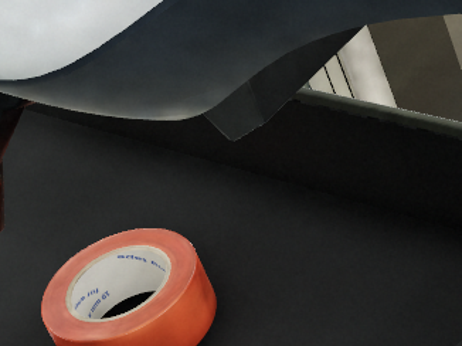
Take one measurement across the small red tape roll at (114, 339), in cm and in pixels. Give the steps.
Physical size ≈ 5.2 cm
Edge pixels: (55, 343), (203, 269)
Size in pixels = √((203 − 55)² + (343 − 269)²) = 165 px
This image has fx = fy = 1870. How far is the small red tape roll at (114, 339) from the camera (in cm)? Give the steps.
Distance from the camera = focal length × physical size ÷ size in pixels = 1870 × 5.2 ÷ 165 = 58.9 cm
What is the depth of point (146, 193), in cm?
65.9
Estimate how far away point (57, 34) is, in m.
0.230
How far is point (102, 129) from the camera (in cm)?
70.3
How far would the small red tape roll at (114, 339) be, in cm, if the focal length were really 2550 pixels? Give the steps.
Distance from the camera = focal length × physical size ÷ size in pixels = 2550 × 5.2 ÷ 165 = 80.4 cm
